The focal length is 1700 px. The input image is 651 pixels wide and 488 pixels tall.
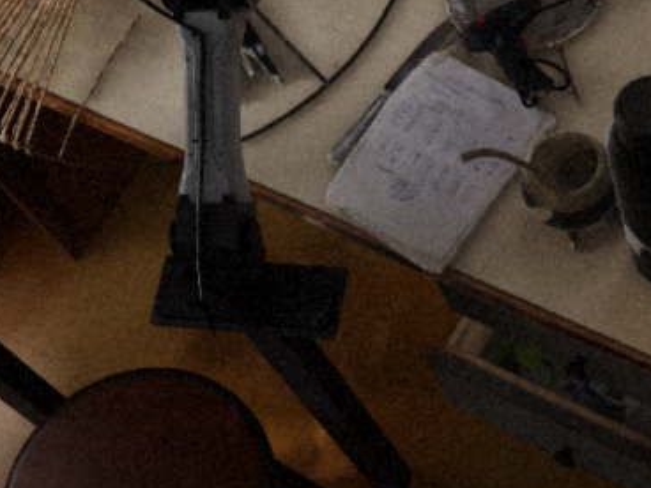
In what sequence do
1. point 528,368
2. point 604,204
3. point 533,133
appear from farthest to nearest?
1. point 528,368
2. point 533,133
3. point 604,204

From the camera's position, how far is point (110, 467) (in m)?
2.15

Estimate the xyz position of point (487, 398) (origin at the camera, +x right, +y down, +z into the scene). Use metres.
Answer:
(0.187, 0.180, 1.963)

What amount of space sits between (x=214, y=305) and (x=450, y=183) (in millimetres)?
287

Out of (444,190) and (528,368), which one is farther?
(528,368)

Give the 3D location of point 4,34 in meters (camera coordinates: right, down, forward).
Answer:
(-0.377, -0.248, 2.052)

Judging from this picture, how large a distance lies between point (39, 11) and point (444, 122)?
0.50 m

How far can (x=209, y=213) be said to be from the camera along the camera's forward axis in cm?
174.9

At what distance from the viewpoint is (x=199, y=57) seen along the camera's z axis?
1744 millimetres

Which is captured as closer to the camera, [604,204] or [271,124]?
[604,204]

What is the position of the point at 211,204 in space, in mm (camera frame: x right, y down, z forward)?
(-115, -41, 1748)

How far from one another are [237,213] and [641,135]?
45.2 cm

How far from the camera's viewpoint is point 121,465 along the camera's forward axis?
214.2 cm

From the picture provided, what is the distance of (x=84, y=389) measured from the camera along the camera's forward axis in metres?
2.20

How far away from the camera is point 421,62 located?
1.92 meters

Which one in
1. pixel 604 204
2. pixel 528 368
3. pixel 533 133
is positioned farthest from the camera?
pixel 528 368

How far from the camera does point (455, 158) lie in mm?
1862

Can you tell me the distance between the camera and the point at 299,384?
2071 millimetres

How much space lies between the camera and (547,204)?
5.598ft

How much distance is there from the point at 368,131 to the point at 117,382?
1.707ft

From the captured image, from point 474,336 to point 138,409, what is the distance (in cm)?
45.0

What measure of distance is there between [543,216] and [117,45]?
24.03 inches
